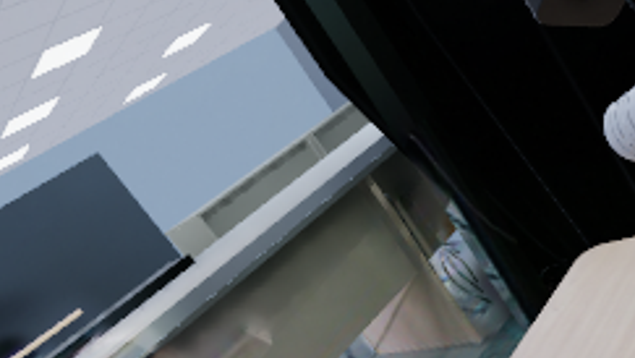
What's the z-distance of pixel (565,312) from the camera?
53.7 centimetres
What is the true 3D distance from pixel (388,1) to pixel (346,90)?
29.3 centimetres
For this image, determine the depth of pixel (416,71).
162.9 centimetres
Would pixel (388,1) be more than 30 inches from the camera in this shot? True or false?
true
